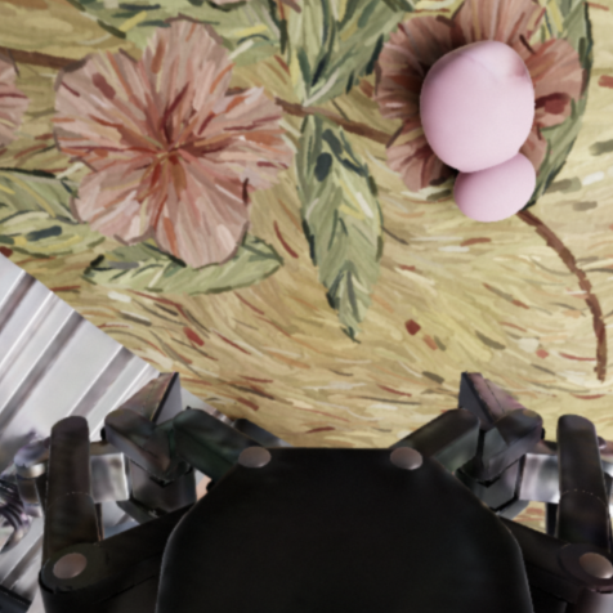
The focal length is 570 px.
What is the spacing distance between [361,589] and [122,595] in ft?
0.14

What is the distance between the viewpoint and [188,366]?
15.60 inches

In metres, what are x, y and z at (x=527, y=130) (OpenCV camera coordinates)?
(0.122, -0.097, 0.314)

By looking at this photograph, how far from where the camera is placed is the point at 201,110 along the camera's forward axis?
0.34 m

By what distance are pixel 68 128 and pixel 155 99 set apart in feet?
0.18

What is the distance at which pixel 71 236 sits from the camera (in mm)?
364

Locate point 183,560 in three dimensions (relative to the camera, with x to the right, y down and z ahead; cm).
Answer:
(-2.0, 4.2, 9.4)

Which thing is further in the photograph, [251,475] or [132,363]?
[132,363]

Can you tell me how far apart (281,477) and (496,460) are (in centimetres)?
5.9

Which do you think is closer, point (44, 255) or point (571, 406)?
point (44, 255)

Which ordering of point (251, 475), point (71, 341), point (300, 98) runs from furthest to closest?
point (71, 341), point (300, 98), point (251, 475)

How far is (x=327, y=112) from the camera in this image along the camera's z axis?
1.108 feet

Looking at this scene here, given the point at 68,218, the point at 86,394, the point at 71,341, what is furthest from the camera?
the point at 86,394

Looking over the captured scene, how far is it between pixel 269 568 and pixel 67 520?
2.02 inches

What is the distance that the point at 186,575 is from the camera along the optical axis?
0.09 meters

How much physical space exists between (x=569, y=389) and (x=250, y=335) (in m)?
0.23

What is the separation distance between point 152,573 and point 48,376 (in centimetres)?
33.7

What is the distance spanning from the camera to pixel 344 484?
0.11 metres

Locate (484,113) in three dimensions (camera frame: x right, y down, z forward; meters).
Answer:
(0.094, -0.101, 0.300)

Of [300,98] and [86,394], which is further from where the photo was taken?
[86,394]

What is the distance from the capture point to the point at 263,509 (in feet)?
0.34

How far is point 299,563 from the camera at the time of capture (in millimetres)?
92

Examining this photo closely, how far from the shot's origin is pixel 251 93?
0.33m
